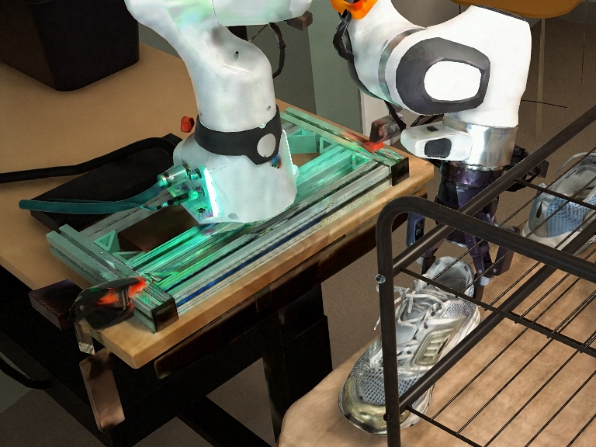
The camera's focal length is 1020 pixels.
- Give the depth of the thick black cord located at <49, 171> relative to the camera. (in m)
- 1.73 meters.
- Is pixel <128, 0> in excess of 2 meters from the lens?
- No.
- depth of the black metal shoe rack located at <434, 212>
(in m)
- 0.82 meters.
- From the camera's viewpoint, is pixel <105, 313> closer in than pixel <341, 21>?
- No.
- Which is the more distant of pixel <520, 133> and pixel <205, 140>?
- Pixel <520, 133>.
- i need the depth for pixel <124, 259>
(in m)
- 1.47 meters.
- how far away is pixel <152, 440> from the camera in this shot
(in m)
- 2.27 meters.
